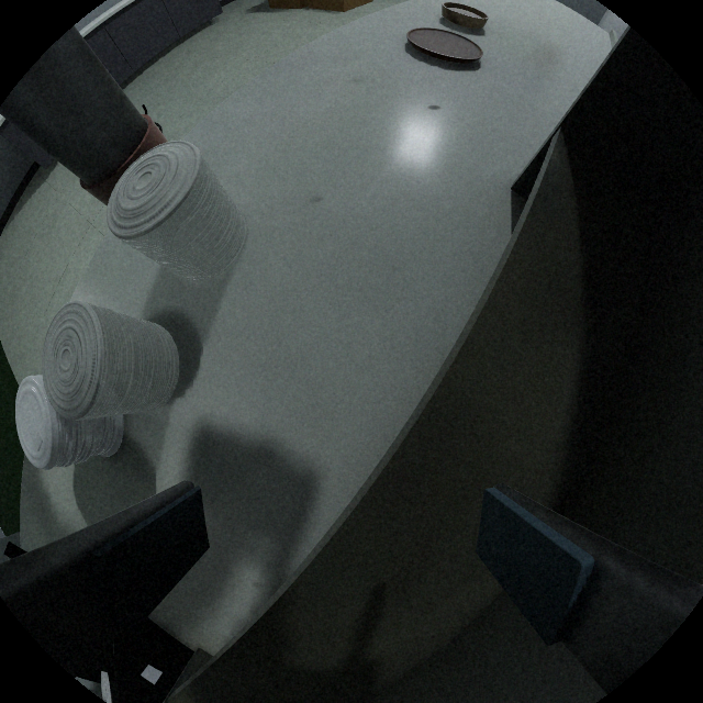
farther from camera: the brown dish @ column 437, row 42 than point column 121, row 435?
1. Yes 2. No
1
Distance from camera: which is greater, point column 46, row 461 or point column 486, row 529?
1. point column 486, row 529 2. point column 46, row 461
2
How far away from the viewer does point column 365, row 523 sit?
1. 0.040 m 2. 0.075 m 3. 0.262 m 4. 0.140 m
4
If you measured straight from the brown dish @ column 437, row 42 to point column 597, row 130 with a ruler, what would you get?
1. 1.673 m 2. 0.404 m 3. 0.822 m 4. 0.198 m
2
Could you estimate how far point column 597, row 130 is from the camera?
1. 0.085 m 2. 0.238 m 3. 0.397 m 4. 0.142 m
4
